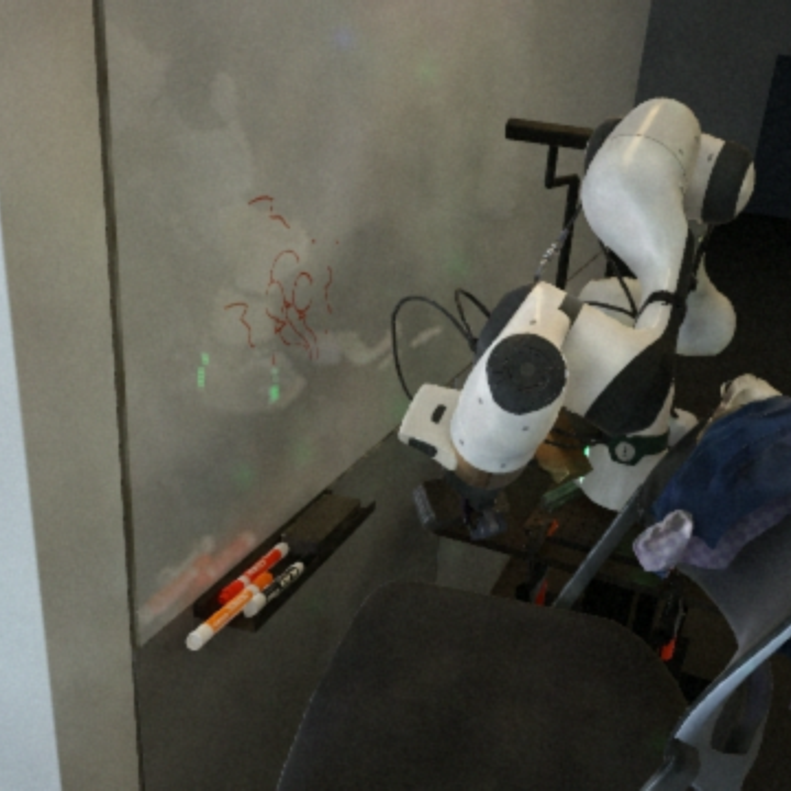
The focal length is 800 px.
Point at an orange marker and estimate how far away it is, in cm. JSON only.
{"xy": [212, 629], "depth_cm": 86.6}
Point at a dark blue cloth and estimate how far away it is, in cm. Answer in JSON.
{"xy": [783, 440], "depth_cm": 85.2}
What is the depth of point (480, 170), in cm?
153.4
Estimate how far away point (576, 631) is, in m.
1.183
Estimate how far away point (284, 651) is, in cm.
115.8
